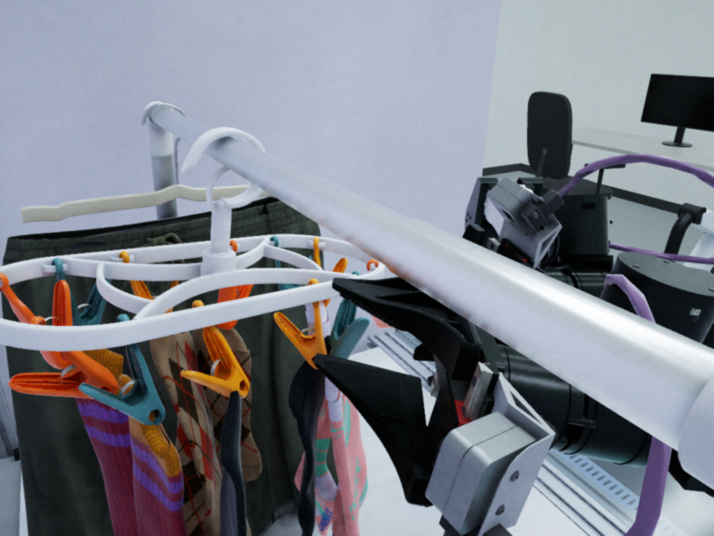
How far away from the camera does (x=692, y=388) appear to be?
0.097 m

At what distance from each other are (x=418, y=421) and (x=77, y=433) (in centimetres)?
45.1

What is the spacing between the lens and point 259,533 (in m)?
0.734

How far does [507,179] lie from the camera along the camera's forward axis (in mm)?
462

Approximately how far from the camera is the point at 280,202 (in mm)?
624

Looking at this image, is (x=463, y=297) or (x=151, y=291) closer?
(x=463, y=297)

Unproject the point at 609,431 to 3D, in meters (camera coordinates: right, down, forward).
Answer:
(0.145, 0.094, 0.299)

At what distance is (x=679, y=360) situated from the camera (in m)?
0.101

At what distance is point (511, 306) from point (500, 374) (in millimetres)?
153

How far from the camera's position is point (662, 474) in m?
0.182

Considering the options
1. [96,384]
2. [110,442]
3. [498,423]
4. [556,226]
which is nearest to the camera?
[498,423]

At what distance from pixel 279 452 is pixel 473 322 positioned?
65.8cm

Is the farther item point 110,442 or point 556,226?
point 556,226

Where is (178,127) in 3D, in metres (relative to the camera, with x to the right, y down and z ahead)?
(-0.151, -0.119, 0.438)

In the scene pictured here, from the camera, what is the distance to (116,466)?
41.9 cm

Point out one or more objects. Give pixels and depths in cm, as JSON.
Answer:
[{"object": "cream trouser hanger", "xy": [61, 214], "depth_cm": 50.8}, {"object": "black sock", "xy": [307, 386], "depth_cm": 40.9}, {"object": "white clip hanger", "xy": [130, 265], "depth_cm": 36.1}, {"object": "metal clothes rail", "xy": [598, 340], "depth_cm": 11.3}]

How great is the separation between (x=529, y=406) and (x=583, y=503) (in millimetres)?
686

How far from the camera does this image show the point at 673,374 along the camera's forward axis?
10.0cm
